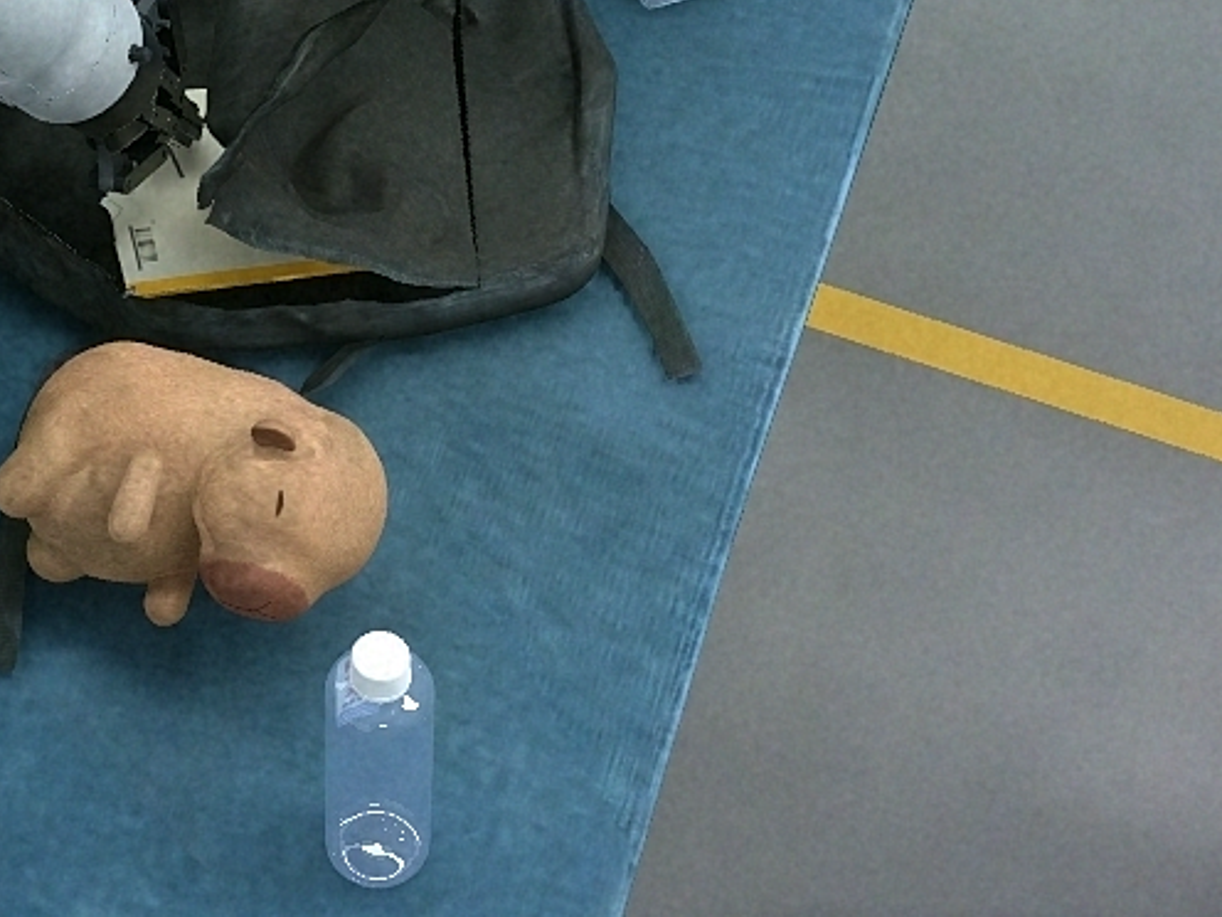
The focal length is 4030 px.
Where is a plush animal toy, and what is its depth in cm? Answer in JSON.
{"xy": [247, 476], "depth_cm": 217.0}
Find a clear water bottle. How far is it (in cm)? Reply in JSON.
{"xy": [385, 748], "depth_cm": 207.8}
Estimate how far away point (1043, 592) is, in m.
3.257
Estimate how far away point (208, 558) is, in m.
2.185
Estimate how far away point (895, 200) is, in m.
3.483
